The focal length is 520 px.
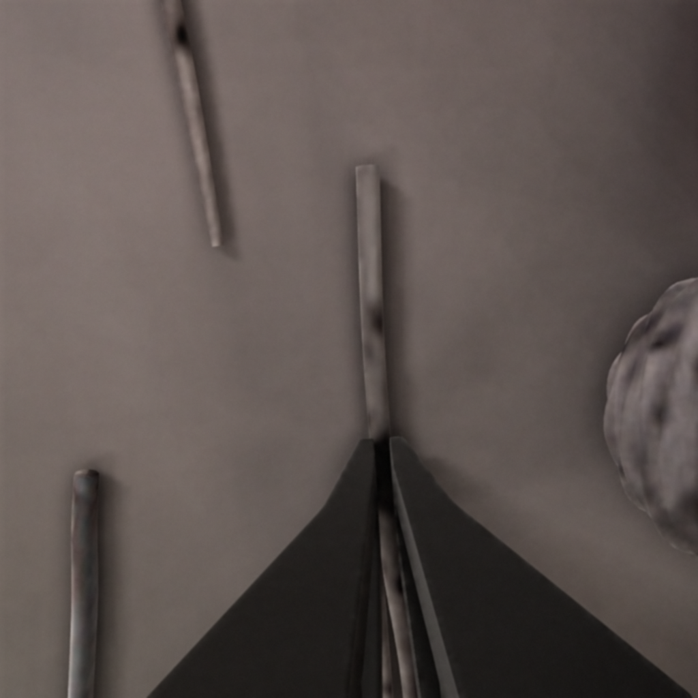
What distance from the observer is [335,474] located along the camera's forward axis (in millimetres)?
122

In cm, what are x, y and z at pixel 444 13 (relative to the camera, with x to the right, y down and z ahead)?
(2.0, -6.9, 10.6)

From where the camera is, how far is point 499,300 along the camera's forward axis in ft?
0.394

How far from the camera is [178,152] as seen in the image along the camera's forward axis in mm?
103

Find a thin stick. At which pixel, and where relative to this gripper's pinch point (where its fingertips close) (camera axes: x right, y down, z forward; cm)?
(200, 143), offset (-3.7, -6.5, -1.8)

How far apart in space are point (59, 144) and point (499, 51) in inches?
3.60

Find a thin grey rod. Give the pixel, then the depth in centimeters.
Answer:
[86,644], 11.4 centimeters

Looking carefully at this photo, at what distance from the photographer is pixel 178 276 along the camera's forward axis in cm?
10.7

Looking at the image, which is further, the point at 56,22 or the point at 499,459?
the point at 499,459

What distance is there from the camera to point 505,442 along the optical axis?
0.418 feet

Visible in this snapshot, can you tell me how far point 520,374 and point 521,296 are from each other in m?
0.019

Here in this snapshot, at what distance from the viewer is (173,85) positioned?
0.330 feet

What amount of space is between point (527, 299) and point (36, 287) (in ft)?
0.348

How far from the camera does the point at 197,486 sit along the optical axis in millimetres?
117

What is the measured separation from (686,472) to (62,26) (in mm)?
140

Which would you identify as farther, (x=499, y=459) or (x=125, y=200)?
(x=499, y=459)

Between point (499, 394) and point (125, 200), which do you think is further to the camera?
point (499, 394)

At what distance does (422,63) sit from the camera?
4.23 inches

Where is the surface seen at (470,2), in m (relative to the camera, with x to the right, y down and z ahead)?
(0.025, -0.072, 0.107)
